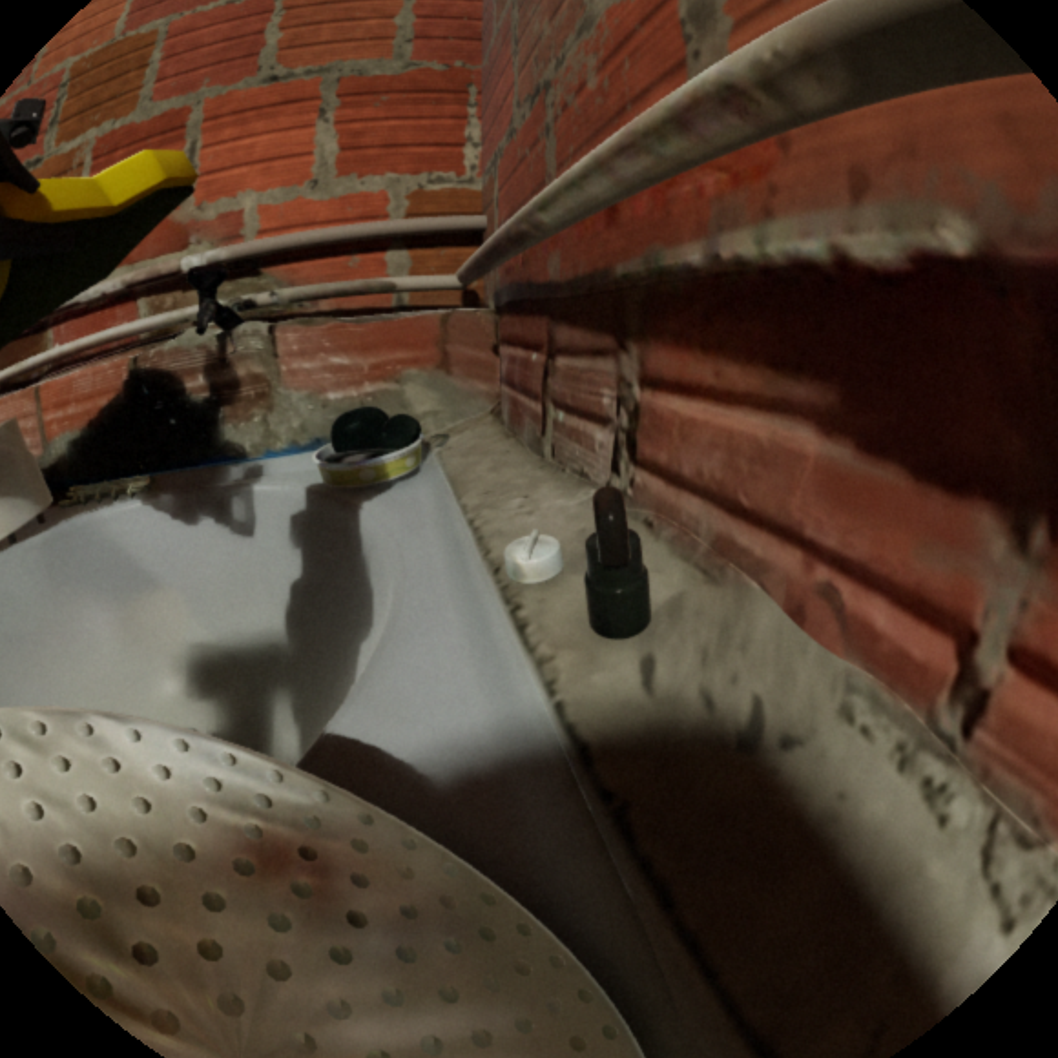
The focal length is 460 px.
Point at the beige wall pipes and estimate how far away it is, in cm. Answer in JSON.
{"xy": [695, 121], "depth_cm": 8.2}
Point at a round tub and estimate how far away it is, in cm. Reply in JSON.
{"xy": [407, 462], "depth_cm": 42.0}
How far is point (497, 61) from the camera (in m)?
0.37
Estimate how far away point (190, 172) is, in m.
0.12
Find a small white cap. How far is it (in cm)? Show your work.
Position in the image: (524, 562)
Endpoints: (505, 563), (561, 549)
Size in pixels = √((561 - 505)² + (563 - 549)²) = 58 px
Actual size ≈ 2.6 cm
Distance from the camera = focal length · actual size / size in pixels = 460 · 2.6 / 58 = 20.6 cm
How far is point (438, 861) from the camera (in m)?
0.07
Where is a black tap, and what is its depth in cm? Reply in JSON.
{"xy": [207, 303], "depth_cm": 37.1}
